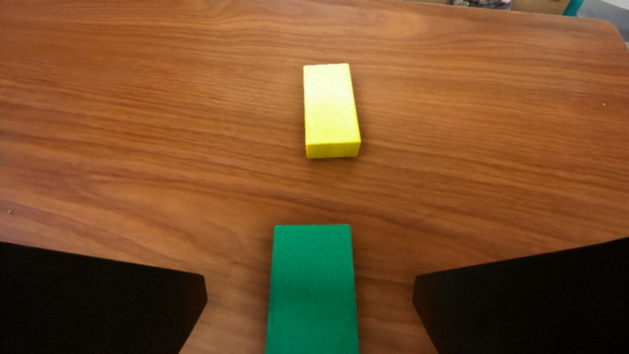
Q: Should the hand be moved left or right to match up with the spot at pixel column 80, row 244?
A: left
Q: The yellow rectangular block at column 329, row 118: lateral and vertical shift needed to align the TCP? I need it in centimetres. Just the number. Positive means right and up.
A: (+1.0, +5.6)
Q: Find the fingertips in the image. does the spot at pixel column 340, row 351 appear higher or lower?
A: lower
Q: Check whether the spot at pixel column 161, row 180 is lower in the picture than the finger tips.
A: no
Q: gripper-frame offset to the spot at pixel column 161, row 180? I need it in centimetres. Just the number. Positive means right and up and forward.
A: (-8.4, +2.3, +5.7)
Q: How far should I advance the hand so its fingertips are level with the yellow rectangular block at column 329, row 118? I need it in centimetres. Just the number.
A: 6.3
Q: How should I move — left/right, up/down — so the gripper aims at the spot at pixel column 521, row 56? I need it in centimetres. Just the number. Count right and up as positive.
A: (+14.8, +9.6)
